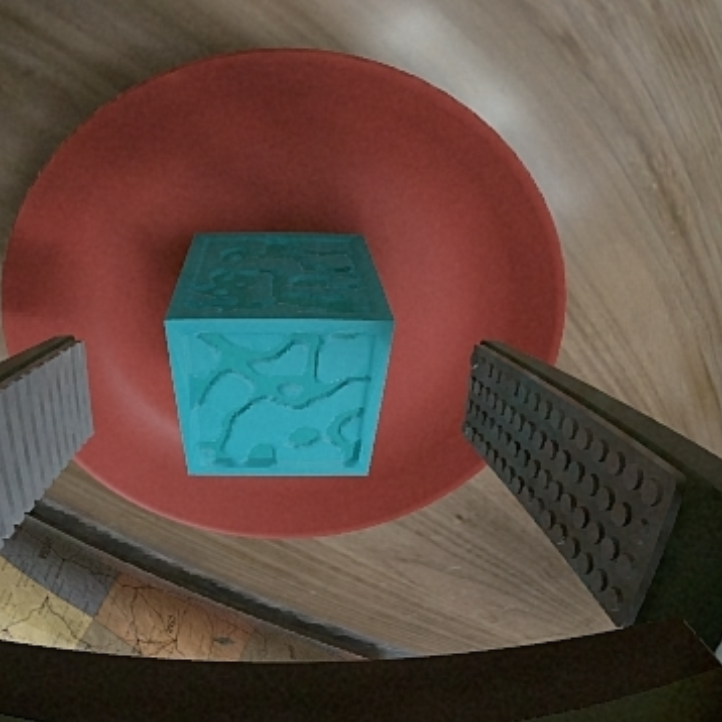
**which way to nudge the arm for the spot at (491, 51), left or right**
right

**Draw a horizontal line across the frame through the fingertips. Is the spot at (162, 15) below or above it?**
above

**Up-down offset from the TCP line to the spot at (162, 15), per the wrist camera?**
10 centimetres up

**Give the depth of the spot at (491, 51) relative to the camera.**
approx. 11 centimetres

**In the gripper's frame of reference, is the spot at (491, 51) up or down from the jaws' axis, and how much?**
9 centimetres up

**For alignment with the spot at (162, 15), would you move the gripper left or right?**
left

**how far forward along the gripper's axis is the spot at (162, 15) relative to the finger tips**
approx. 2 centimetres

